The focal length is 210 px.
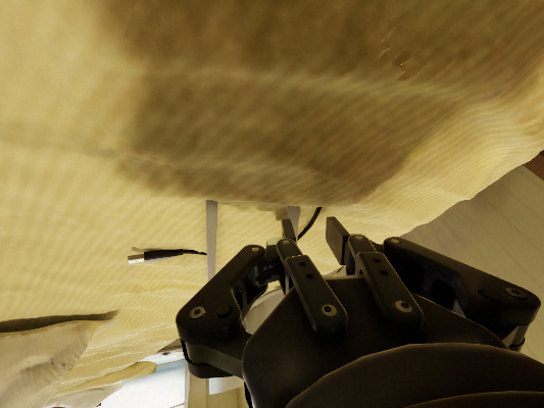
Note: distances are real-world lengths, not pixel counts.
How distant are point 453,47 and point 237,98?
0.303 feet

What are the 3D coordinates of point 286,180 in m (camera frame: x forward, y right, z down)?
(0.136, 0.009, -0.016)

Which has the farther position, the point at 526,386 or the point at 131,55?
the point at 131,55

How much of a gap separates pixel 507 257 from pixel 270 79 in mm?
1359

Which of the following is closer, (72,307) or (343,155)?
(343,155)

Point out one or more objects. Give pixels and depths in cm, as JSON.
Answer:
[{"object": "black cable", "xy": [147, 257], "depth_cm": 18.4}]

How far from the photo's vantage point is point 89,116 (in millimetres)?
86

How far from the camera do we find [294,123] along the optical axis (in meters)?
0.103

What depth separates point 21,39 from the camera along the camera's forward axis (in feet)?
0.224

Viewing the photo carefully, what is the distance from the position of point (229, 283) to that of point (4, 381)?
0.318 m

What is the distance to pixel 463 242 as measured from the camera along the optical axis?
3.426 ft

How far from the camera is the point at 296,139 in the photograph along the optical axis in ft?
0.362

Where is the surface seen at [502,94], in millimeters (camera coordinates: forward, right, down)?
(119, 128, -61)

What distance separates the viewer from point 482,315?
7.8cm

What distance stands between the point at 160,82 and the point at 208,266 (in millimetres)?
191

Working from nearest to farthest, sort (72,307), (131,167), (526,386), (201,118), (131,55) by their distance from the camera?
(526,386), (131,55), (201,118), (131,167), (72,307)

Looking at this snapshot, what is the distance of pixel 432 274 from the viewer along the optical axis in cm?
10.2

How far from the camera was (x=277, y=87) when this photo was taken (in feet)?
0.285
